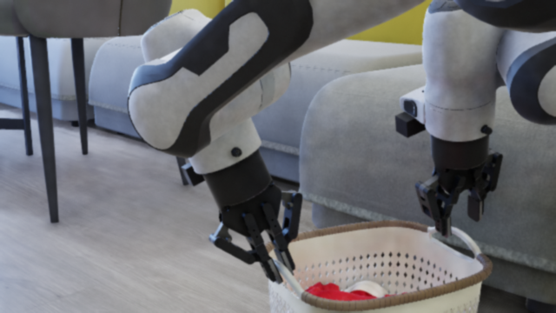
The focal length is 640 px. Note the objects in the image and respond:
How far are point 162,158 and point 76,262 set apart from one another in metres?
0.773

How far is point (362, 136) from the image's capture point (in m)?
1.122

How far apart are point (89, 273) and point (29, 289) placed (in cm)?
10.8

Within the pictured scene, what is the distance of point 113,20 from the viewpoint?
4.647ft

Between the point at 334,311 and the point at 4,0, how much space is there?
3.413 ft

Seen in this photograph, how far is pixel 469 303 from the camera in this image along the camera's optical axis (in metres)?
0.832

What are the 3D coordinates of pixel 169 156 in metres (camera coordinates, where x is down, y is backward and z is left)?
(-0.001, -1.988, 0.338)

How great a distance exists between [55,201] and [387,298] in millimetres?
903

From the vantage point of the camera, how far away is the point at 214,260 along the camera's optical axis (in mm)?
1224

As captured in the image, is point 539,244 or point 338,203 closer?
point 539,244

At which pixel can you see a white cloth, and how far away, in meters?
(373, 291), 0.983 meters

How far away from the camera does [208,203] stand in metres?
1.548

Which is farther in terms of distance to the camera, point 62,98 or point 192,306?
point 62,98

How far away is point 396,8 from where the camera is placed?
471 mm

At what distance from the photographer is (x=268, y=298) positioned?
3.527 ft

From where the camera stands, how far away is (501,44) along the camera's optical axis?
74.4cm

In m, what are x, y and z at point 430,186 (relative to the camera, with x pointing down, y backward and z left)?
(0.040, -0.848, -0.203)

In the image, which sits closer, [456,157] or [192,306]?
[456,157]
